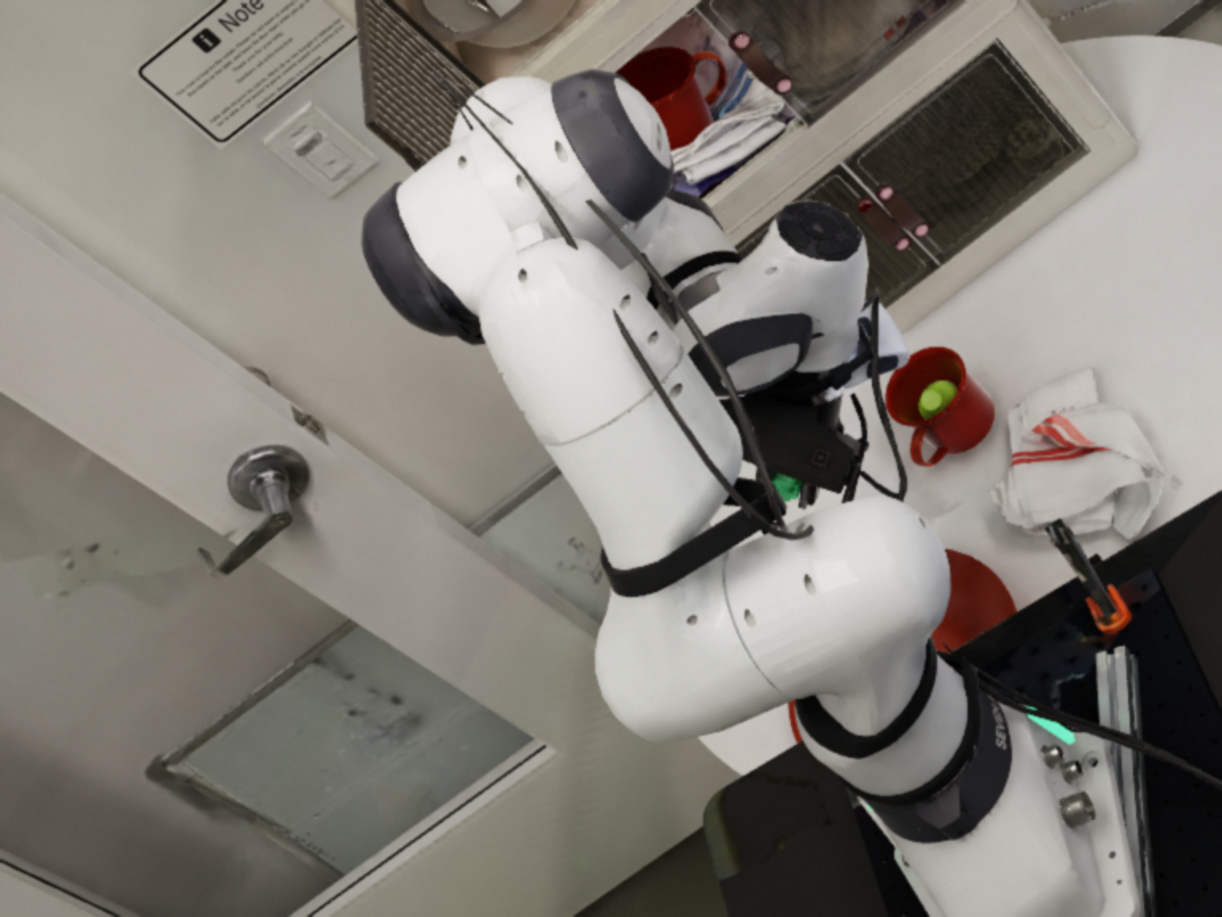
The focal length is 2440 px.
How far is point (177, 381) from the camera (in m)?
2.631
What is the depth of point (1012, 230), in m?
2.589
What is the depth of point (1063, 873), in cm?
172.6
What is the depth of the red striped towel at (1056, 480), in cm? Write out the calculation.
Actual size ~ 15.5 cm
Opposite edges: (1003, 514), (1139, 429)
Size in the image = sqrt((1139 - 1003)**2 + (514 - 429)**2) = 160 px
Depth = focal length * actual size / size in the image = 2440 * 15.5 / 160 = 236.4 cm
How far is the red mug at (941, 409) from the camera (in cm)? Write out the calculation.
Actual size ~ 11.3 cm
Opposite edges: (913, 353), (962, 451)
Size in the image = sqrt((962 - 913)**2 + (451 - 353)**2) = 110 px
Depth = focal length * actual size / size in the image = 2440 * 11.3 / 110 = 250.7 cm
